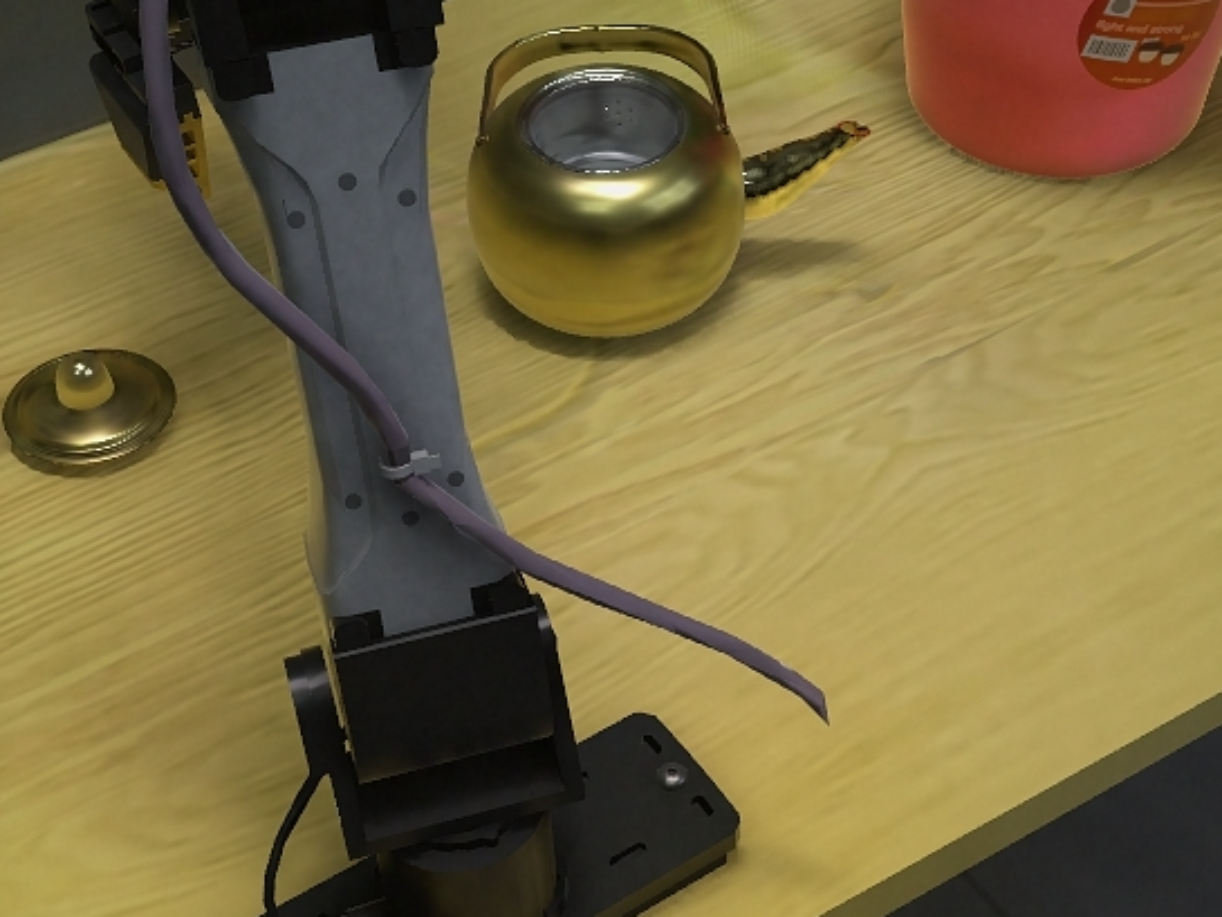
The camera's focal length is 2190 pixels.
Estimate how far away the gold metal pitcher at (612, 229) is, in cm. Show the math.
Physical size ≈ 15.6 cm
Opposite edges: (561, 331), (705, 47)
Size in pixels = sqrt((705 - 561)^2 + (331 - 47)^2) = 318 px
Depth = focal length * physical size / size in pixels = 2190 * 15.6 / 318 = 107.4 cm
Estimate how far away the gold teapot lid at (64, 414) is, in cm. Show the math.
Physical size ≈ 7.7 cm
Opposite edges: (7, 434), (172, 379)
Size in pixels = sqrt((172 - 7)^2 + (434 - 379)^2) = 174 px
Depth = focal length * physical size / size in pixels = 2190 * 7.7 / 174 = 96.9 cm
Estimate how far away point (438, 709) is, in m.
0.707
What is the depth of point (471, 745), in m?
0.722
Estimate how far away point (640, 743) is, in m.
0.844
